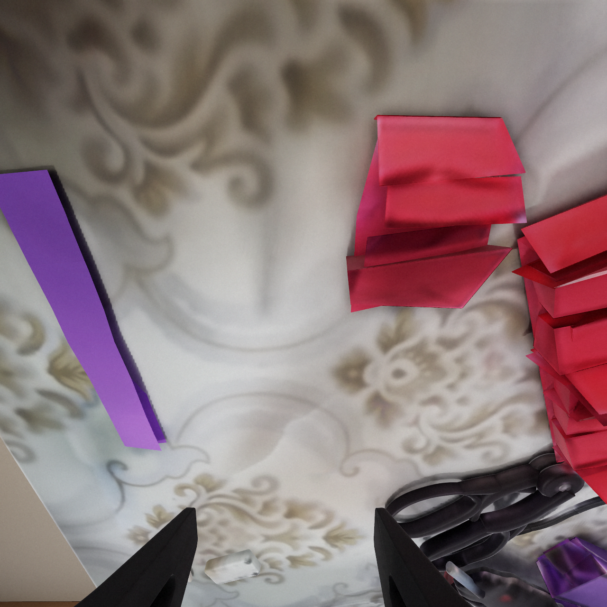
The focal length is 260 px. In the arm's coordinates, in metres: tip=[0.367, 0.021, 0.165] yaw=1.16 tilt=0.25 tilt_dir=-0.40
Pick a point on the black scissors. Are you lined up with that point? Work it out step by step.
Black scissors: pixel (511, 523)
Where the gripper would land: (292, 385)
Error right in the picture ~ 0.141 m
Error up in the picture ~ -0.099 m
Picture right, in the arm's axes = (cos(yaw), sin(yaw)) = (cos(1.16), sin(1.16)) = (0.399, 0.917)
Picture up, in the arm's axes = (-sin(yaw), cos(yaw)) = (-0.917, 0.399)
Move = error right * picture right + error up * picture up = 0.141 * (0.399, 0.917) + (-0.099) * (-0.917, 0.399) = (0.147, 0.090) m
Target = tip + move = (0.367, 0.021) + (0.147, 0.090) = (0.514, 0.111) m
Length of the move = sqrt(0.147**2 + 0.090**2) = 0.172 m
Lined up (within 0.02 m)? 0.172 >= 0.02, so no
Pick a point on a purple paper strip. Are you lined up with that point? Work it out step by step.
Purple paper strip: pixel (41, 234)
Where the gripper would land: (292, 385)
Error right in the picture ~ -0.104 m
Error up in the picture ~ 0.082 m
Picture right, in the arm's axes = (cos(yaw), sin(yaw)) = (cos(1.16), sin(1.16)) = (0.399, 0.917)
Picture up, in the arm's axes = (-sin(yaw), cos(yaw)) = (-0.917, 0.399)
Move = error right * picture right + error up * picture up = -0.104 * (0.399, 0.917) + 0.082 * (-0.917, 0.399) = (-0.117, -0.063) m
Target = tip + move = (0.367, 0.021) + (-0.117, -0.063) = (0.250, -0.042) m
Length of the move = sqrt((-0.117)**2 + (-0.063)**2) = 0.133 m
Lined up (within 0.02 m)? 0.133 >= 0.02, so no
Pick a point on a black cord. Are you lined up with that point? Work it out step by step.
Black cord: pixel (576, 510)
Where the gripper would land: (292, 385)
Error right in the picture ~ 0.190 m
Error up in the picture ~ -0.099 m
Picture right, in the arm's axes = (cos(yaw), sin(yaw)) = (cos(1.16), sin(1.16)) = (0.399, 0.917)
Picture up, in the arm's axes = (-sin(yaw), cos(yaw)) = (-0.917, 0.399)
Move = error right * picture right + error up * picture up = 0.190 * (0.399, 0.917) + (-0.099) * (-0.917, 0.399) = (0.167, 0.135) m
Target = tip + move = (0.367, 0.021) + (0.167, 0.135) = (0.534, 0.156) m
Length of the move = sqrt(0.167**2 + 0.135**2) = 0.215 m
Lined up (within 0.02 m)? 0.215 >= 0.02, so no
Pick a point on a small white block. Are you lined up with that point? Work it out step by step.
Small white block: pixel (235, 565)
Where the gripper would land: (292, 385)
Error right in the picture ~ -0.047 m
Error up in the picture ~ -0.170 m
Picture right, in the arm's axes = (cos(yaw), sin(yaw)) = (cos(1.16), sin(1.16)) = (0.399, 0.917)
Picture up, in the arm's axes = (-sin(yaw), cos(yaw)) = (-0.917, 0.399)
Move = error right * picture right + error up * picture up = -0.047 * (0.399, 0.917) + (-0.170) * (-0.917, 0.399) = (0.137, -0.111) m
Target = tip + move = (0.367, 0.021) + (0.137, -0.111) = (0.504, -0.090) m
Length of the move = sqrt(0.137**2 + (-0.111)**2) = 0.176 m
Lined up (within 0.02 m)? 0.176 >= 0.02, so no
